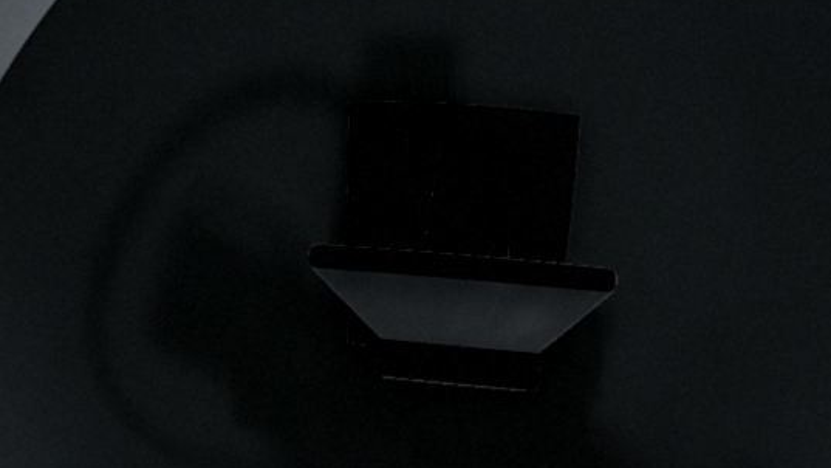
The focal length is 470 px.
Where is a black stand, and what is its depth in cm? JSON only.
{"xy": [432, 271], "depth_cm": 8.0}
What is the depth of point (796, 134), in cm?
12.3
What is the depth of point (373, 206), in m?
0.15
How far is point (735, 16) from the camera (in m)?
0.11
